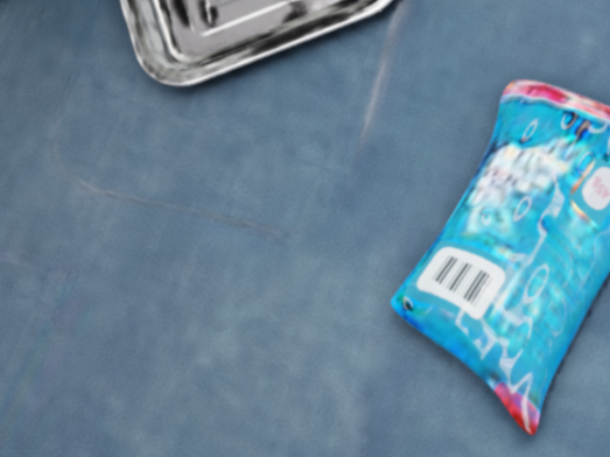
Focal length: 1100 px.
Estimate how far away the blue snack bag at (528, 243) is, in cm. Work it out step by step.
Actual span ≈ 17.9 cm
Edge pixels: (461, 362), (608, 106)
Apparent span = √((608 - 461)² + (362 - 106)²) = 295 px
Depth = focal length × actual span / apparent span = 1100 × 17.9 / 295 = 66.7 cm
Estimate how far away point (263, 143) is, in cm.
72.0
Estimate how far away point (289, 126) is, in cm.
72.1
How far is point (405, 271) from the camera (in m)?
0.689
